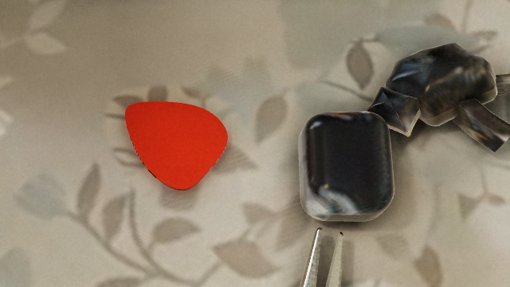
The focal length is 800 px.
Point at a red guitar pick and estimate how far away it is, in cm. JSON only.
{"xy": [160, 141], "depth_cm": 23.3}
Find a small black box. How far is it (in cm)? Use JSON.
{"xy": [342, 185], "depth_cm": 21.6}
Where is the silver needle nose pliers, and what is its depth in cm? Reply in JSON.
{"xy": [311, 281], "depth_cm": 21.5}
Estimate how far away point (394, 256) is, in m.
0.23
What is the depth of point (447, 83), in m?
0.23
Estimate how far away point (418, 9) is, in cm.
26.0
